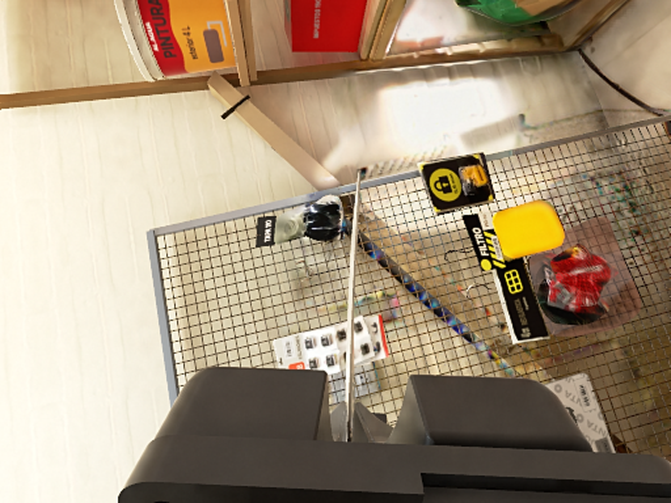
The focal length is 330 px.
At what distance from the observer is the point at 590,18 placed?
39.42 inches

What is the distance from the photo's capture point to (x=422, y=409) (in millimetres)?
42

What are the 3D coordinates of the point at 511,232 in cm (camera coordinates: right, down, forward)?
(43.3, -4.7, 81.4)

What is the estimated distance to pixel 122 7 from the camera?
685mm

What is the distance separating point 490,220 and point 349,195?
35.7cm

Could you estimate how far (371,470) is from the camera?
0.111 feet

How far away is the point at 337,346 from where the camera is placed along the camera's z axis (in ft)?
2.401

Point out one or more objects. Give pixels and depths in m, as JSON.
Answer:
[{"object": "white card", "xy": [382, 354], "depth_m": 0.765}, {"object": "yellow foam filter pack", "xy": [496, 235], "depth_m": 0.812}, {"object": "grey wire rack", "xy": [395, 180], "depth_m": 0.848}]

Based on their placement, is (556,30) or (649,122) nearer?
(649,122)

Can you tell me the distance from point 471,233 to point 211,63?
2.499 ft

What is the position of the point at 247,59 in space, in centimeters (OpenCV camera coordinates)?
(-22.6, -49.1, 84.7)

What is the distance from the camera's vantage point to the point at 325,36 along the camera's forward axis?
3.059 feet

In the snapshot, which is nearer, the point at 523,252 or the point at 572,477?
the point at 572,477

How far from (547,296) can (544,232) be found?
0.157m

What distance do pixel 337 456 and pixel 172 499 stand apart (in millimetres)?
17

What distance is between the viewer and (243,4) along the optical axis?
2.288 ft

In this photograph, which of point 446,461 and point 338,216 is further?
point 338,216

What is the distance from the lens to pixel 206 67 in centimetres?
82.2
